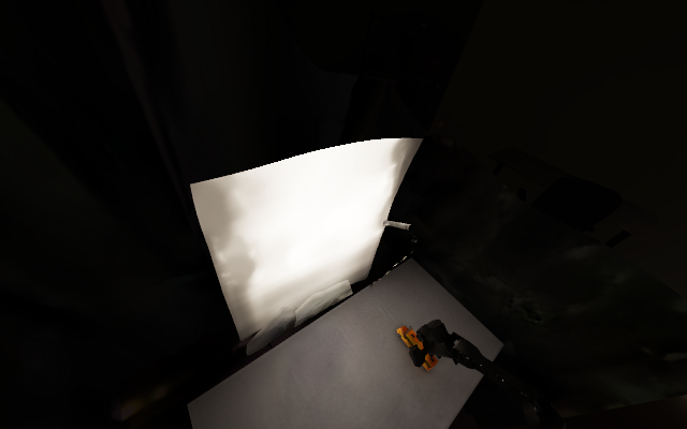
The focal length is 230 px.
(1) closest to cam between pixel (411, 323) and pixel (295, 380)?
A. pixel (295, 380) B. pixel (411, 323)
Solution: A
(2) Distance from camera: which is greater, pixel (317, 337) or pixel (433, 280)?
A. pixel (433, 280) B. pixel (317, 337)
Solution: A
(3) What distance is pixel (430, 290) from the camera at?
A. 23.8 inches B. 50.1 inches
Solution: B
(4) In terms of depth, which comes first from the camera: pixel (400, 325) or pixel (308, 371)?
A. pixel (400, 325) B. pixel (308, 371)
Solution: B
